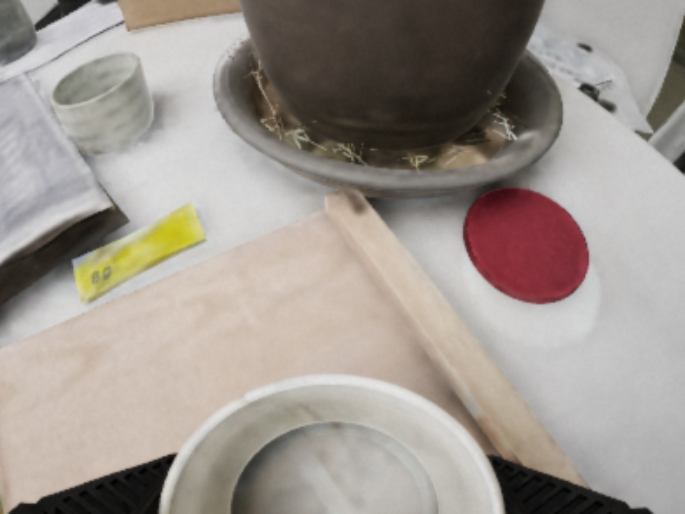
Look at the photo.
The distance between the camera and the white chair near [615, 21] comes out to 76 cm.
The photo places the small grey bowl near [86, 107] at a depth of 23 cm.
The camera's distance to the spot at pixel [649, 77] is greater than its distance to the yellow sachet near [121, 256] by 51 cm.
Comparing how far the spot at pixel [680, 147] and the red round coaster near [519, 238] are from the camera, the nearer is the red round coaster near [519, 238].
From the camera's viewpoint, the closer of the spot at pixel [352, 107] and the spot at pixel [446, 137] is the spot at pixel [352, 107].
The additional distance from the camera to the spot at pixel [77, 177], beyond the spot at pixel [261, 361], is 4 cm.
